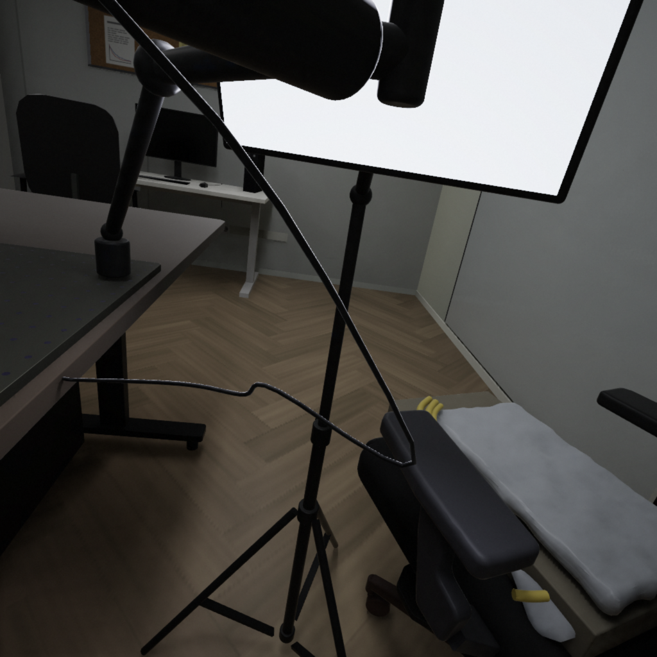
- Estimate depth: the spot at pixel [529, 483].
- 68.3 cm
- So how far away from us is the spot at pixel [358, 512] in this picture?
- 128.0 cm
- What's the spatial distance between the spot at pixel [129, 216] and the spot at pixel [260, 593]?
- 102.2 cm
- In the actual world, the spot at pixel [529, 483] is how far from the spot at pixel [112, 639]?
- 91.8 cm
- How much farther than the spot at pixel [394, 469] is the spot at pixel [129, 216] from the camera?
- 25.0 cm
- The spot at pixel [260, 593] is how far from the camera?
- 99.8 cm
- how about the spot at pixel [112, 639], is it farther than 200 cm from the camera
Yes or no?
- No
